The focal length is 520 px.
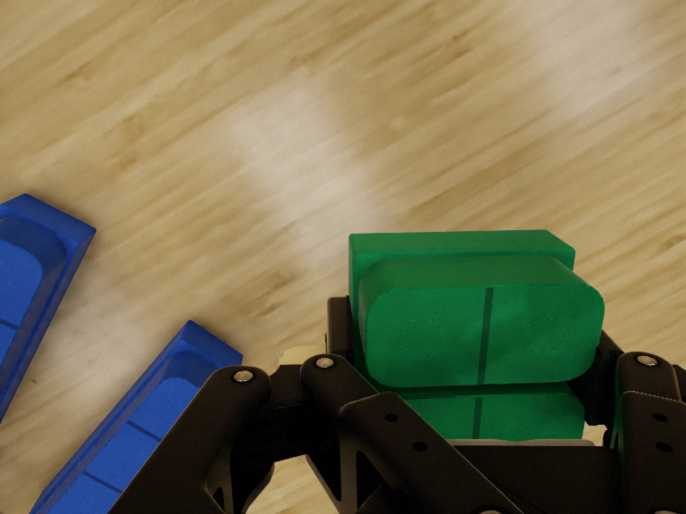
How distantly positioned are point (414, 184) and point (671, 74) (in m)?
0.117

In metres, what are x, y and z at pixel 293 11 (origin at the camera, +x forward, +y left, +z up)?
(0.197, 0.019, 0.094)

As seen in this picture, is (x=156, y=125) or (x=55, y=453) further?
(x=55, y=453)

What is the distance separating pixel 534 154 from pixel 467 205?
3.6 centimetres

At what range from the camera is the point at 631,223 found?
239mm

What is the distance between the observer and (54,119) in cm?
20.3

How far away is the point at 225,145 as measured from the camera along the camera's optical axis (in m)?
0.211

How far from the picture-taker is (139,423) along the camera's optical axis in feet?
0.678

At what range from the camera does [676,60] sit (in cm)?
21.5

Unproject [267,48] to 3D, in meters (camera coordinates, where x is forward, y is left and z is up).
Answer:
(0.200, 0.029, 0.081)

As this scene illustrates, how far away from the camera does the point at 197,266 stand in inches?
8.98

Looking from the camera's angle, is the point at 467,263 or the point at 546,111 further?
the point at 546,111

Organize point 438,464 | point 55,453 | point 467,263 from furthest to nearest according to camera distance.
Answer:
point 55,453, point 467,263, point 438,464

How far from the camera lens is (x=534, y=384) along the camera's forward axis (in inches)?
5.47

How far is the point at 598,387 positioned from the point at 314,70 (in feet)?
0.495

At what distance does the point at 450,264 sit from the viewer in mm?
137

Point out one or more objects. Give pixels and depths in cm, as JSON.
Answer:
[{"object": "green block", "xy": [501, 277], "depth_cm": 12.8}]

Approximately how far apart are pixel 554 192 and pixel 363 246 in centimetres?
12.5
